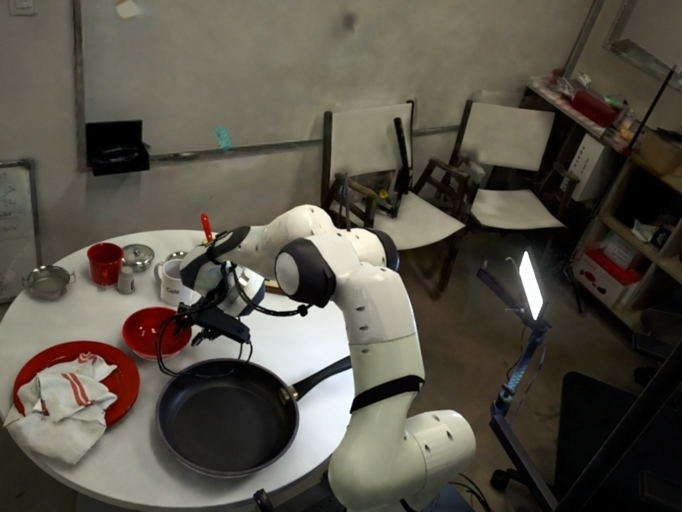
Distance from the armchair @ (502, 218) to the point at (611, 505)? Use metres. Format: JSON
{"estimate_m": 1.56}

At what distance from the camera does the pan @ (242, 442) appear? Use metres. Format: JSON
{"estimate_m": 1.47}

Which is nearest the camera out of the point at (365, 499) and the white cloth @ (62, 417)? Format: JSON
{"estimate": "point at (365, 499)"}

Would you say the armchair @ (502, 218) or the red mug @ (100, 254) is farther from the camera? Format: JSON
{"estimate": "armchair"}

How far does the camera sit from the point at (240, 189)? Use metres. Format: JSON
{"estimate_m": 2.92}

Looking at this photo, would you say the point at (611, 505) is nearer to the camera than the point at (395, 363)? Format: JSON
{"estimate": false}

